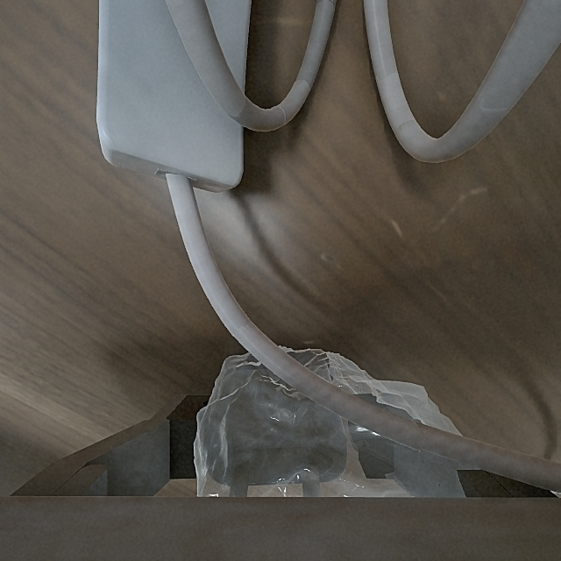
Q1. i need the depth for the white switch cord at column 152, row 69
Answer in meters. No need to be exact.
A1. 0.03 m from the camera.

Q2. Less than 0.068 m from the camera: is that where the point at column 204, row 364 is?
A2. no

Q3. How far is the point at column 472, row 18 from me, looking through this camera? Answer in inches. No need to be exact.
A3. 2 in from the camera.

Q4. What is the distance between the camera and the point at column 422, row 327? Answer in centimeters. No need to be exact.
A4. 8 cm or so.

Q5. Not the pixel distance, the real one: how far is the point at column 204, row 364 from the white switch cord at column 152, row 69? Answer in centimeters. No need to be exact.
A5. They're about 9 cm apart.

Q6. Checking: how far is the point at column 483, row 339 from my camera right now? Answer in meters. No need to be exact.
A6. 0.08 m, roughly.

